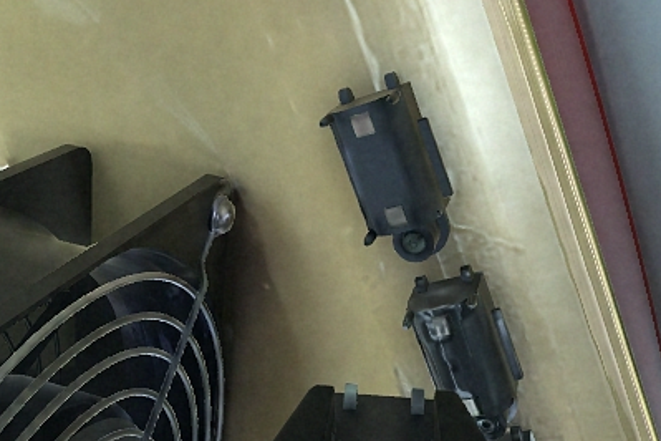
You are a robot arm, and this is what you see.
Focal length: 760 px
What's the along-axis gap between the gripper tips and the dark grey plastic housing at (454, 362)? About 3.5 centimetres, forward only.
gripper axis vs the dark grey plastic housing at (454, 362): inside 1 centimetre? Answer yes or no. No.
